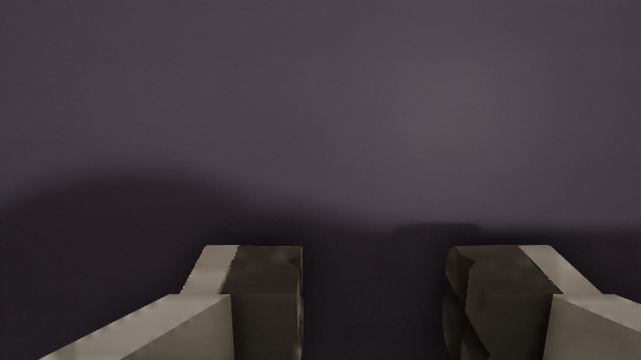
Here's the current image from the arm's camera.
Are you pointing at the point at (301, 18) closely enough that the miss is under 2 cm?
no

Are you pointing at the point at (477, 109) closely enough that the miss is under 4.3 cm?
yes

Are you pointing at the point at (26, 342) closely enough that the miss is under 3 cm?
no

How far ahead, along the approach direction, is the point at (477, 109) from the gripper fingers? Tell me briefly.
That'd be 1.8 cm.

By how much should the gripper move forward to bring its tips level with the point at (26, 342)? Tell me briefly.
Approx. 1.0 cm.

